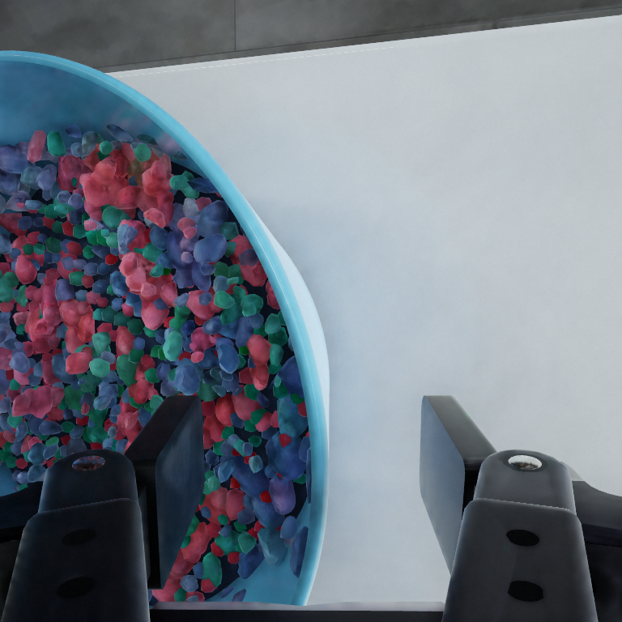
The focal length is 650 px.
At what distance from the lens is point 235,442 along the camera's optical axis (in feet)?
0.586

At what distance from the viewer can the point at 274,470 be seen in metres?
0.176

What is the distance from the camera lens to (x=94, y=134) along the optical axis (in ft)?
0.578

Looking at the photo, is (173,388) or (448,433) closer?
(448,433)

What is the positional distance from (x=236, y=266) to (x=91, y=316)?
5.9cm

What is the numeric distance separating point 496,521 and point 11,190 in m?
0.184

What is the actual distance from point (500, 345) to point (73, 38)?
139.4 centimetres

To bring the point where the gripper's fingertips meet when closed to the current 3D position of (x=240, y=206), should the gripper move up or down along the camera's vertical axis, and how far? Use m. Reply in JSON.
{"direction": "up", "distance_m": 0.047}

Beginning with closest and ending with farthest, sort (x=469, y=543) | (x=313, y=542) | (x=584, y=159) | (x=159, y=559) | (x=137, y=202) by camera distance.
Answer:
(x=469, y=543) → (x=159, y=559) → (x=313, y=542) → (x=584, y=159) → (x=137, y=202)

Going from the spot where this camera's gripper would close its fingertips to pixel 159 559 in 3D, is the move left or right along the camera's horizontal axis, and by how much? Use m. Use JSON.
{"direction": "left", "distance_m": 0.023}

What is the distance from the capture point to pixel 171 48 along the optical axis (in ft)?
4.035

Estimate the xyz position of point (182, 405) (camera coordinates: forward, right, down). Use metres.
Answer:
(0.126, -0.025, 0.018)

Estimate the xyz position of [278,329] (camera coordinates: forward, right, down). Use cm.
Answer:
(16.6, -0.8, 0.5)

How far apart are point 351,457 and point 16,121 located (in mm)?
136

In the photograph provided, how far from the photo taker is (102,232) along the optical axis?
0.177 m

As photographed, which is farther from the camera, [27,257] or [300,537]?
[27,257]

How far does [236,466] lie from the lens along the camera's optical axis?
0.184 meters

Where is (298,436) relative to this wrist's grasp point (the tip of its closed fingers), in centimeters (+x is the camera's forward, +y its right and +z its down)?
(3.2, -0.3, 0.6)

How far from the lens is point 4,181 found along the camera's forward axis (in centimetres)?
19.6

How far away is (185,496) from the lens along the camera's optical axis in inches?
4.73

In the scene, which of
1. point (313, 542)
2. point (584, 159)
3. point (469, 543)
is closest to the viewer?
point (469, 543)

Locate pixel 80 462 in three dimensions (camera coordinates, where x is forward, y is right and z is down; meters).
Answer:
(0.090, -0.032, 0.021)

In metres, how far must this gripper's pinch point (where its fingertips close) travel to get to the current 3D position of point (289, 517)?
0.043

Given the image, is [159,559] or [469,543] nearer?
[469,543]

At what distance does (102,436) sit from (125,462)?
12.7cm

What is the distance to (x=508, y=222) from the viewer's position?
16.9 cm

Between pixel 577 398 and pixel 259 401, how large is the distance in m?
0.082
